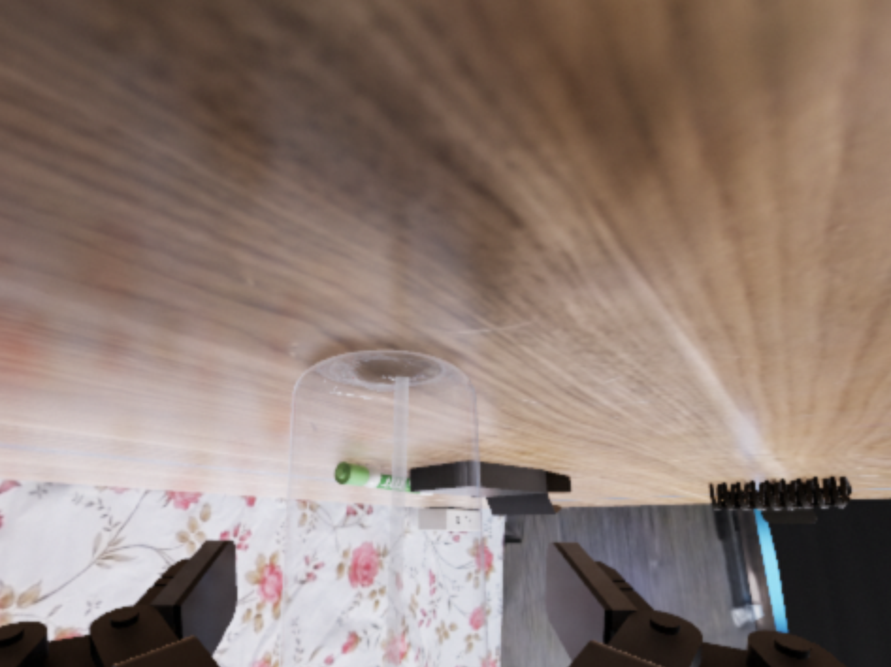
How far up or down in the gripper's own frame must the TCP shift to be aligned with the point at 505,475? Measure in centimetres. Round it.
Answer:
down by 4 cm
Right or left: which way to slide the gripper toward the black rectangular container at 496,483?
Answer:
right
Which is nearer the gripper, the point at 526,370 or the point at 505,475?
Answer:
the point at 526,370
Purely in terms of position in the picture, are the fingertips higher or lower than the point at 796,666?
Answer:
higher
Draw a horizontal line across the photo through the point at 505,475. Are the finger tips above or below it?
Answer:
below
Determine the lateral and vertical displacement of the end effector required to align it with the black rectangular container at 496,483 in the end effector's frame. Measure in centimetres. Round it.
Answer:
right by 8 cm, down by 5 cm
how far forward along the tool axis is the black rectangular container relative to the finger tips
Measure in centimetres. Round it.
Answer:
24 cm
